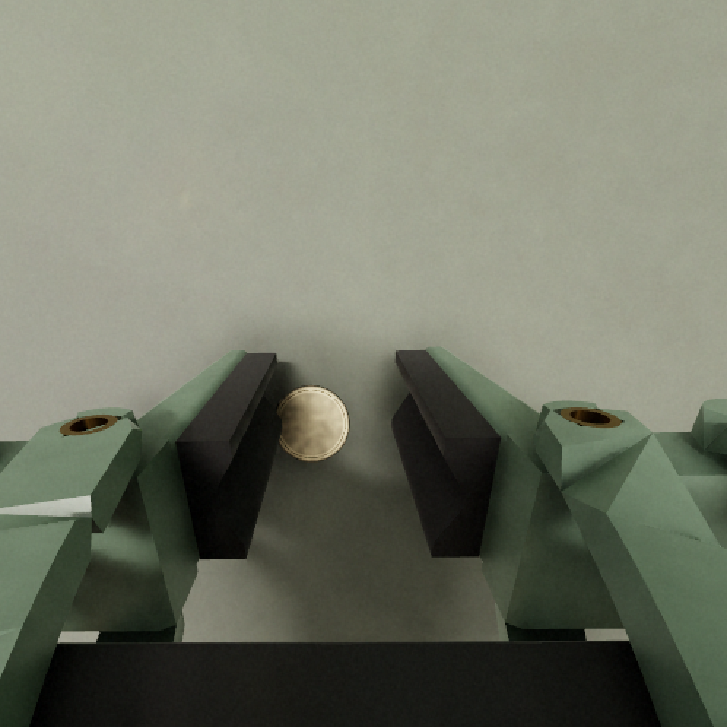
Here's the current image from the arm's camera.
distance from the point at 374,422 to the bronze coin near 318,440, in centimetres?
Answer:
roughly 1.7 centimetres
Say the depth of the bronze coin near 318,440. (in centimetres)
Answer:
roughly 11.2 centimetres
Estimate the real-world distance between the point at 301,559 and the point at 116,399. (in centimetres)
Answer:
roughly 7.4 centimetres
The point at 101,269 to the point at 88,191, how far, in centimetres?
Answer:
roughly 2.1 centimetres
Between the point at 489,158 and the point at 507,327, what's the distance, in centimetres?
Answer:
roughly 4.6 centimetres
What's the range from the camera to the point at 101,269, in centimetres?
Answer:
roughly 11.3 centimetres
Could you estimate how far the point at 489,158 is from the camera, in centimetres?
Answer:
roughly 12.6 centimetres
